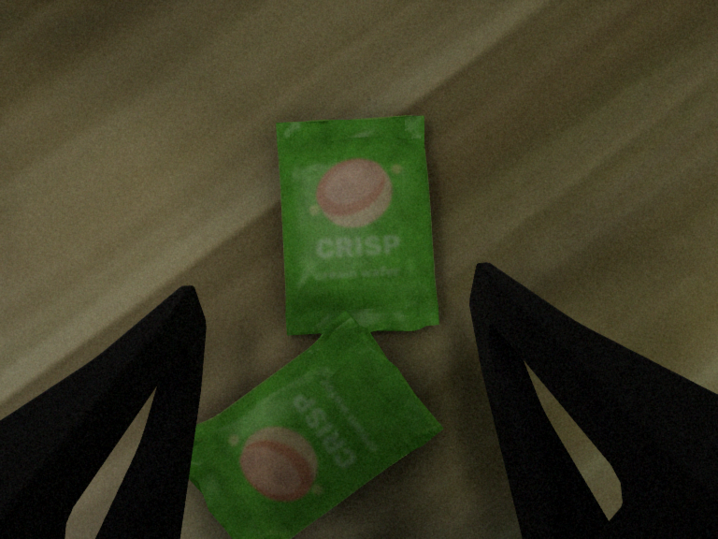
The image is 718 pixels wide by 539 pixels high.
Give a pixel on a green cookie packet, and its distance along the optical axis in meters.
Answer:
(334, 209), 0.153 meters

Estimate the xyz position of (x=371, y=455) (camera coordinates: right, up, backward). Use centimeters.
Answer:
(0.4, -5.7, -14.7)

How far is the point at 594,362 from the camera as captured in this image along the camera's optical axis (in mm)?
69

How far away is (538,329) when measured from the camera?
0.264 ft

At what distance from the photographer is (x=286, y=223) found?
0.155m

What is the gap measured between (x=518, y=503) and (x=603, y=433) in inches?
1.66

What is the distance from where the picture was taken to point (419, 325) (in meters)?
0.157

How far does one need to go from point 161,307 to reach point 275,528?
0.088 m

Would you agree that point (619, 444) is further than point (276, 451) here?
No

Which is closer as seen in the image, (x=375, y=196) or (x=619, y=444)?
(x=619, y=444)

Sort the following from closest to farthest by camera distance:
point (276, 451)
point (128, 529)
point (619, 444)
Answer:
1. point (619, 444)
2. point (128, 529)
3. point (276, 451)

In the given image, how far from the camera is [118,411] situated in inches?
2.95

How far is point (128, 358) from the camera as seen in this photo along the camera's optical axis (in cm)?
8.0

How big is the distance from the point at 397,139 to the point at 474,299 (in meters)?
0.071

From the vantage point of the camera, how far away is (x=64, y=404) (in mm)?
69

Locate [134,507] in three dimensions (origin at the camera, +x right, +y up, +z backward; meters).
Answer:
(-0.044, -0.047, -0.093)

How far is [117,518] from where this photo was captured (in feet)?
0.303

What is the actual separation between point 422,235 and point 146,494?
0.104m
